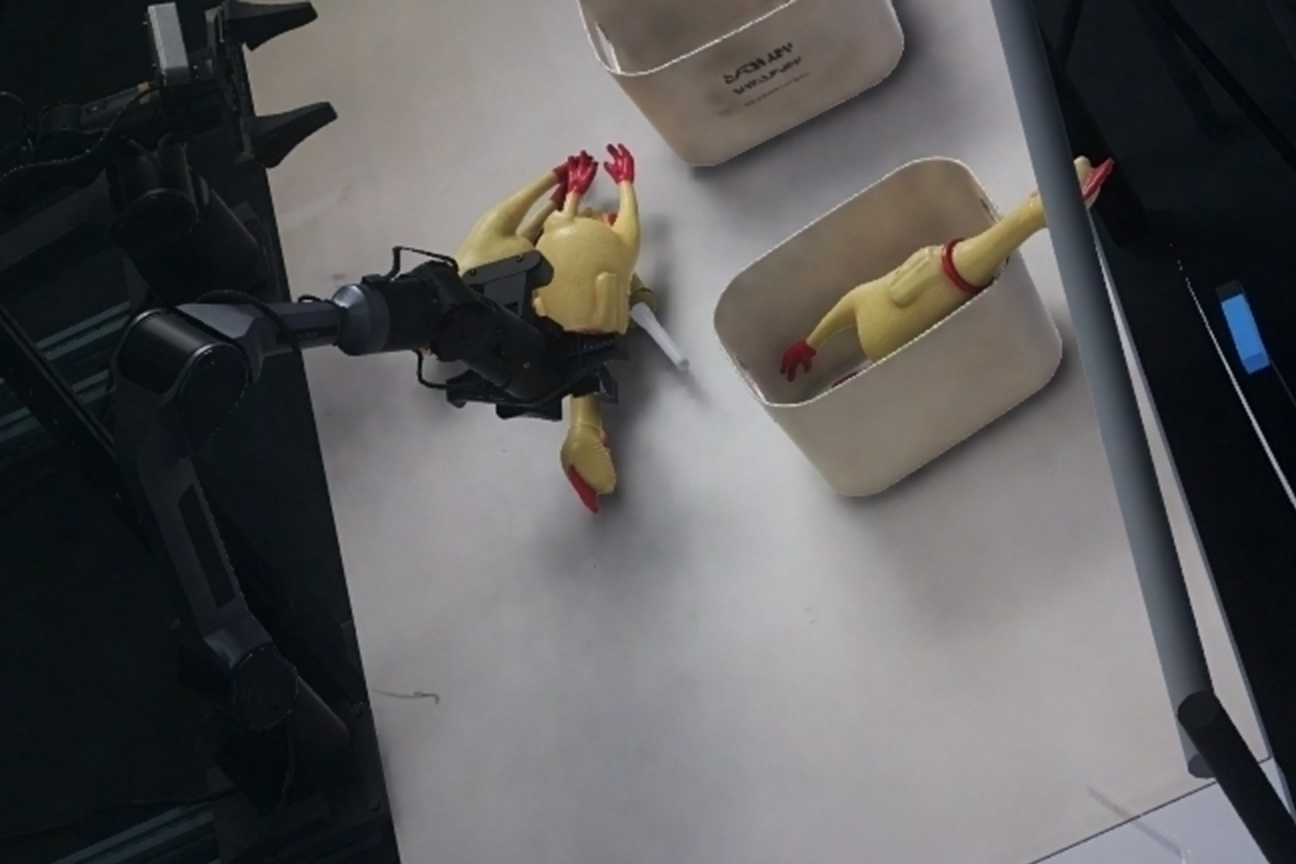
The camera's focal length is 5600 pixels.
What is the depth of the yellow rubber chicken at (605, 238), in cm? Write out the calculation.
True size ≈ 8.8 cm
Opposite edges: (540, 236), (641, 240)
Apparent size = sqrt((641 - 540)^2 + (240 - 236)^2) = 101 px
Depth = focal length * true size / apparent size = 5600 * 8.8 / 101 = 487.9 cm
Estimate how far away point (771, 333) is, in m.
4.62
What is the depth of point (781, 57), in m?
4.79
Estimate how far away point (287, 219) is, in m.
5.05
